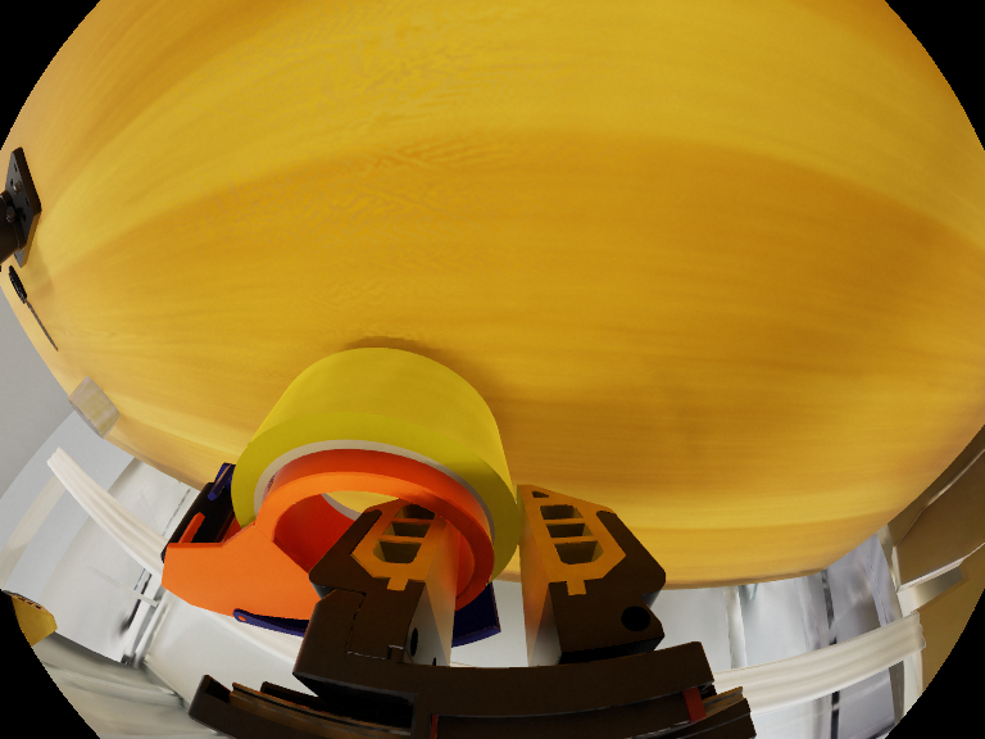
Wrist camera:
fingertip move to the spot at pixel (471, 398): 0.6 centimeters left / 3.3 centimeters up / 1.5 centimeters forward
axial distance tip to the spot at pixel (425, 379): 0.7 centimeters
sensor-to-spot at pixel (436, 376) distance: 12.3 centimeters
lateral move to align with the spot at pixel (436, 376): 1.7 centimeters left
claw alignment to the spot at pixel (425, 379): 2.0 centimeters left / 4.4 centimeters up
